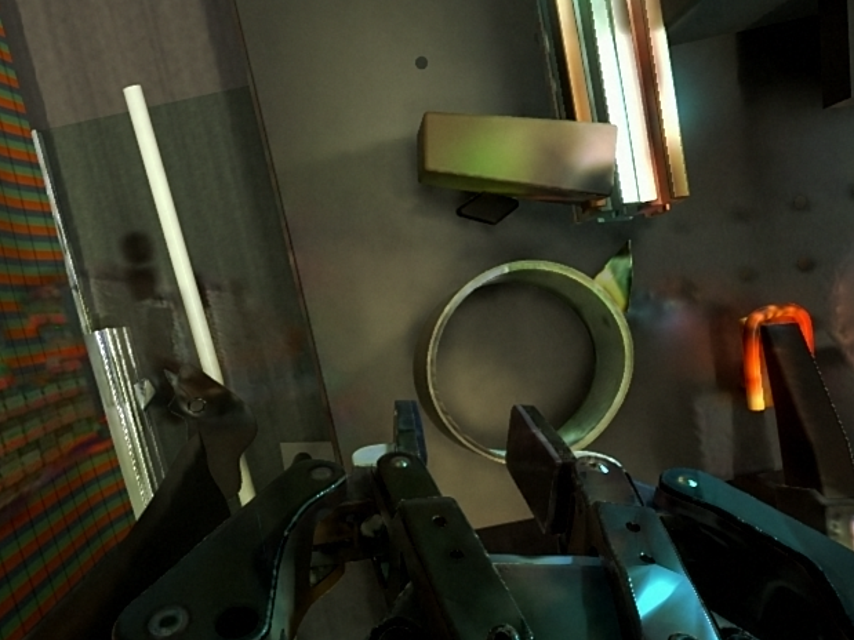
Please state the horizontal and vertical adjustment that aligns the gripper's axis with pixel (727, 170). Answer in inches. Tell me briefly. Move the gripper 4.9 in right and 3.2 in up.
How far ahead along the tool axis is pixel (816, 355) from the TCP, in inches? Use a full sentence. Projected onto the approach axis, the distance from the fingertips to pixel (816, 355) comes to 2.7 in.
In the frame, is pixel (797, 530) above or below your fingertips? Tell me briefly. Pixel (797, 530) appears below the fingertips in the frame.
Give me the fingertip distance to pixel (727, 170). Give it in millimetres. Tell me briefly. The distance separating pixel (727, 170) from the fingertips is 170 mm.
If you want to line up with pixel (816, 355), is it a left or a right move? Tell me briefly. To reach pixel (816, 355), the hand has to go right.
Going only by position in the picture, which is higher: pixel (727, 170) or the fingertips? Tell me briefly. In the picture, pixel (727, 170) appears higher than the fingertips.
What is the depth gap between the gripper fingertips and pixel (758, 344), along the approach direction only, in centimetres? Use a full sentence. The approach depth from the fingertips to pixel (758, 344) is about 4.9 cm.
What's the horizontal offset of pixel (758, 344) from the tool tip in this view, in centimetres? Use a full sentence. The lateral offset of pixel (758, 344) from the gripper fingertips is 12.7 cm right.
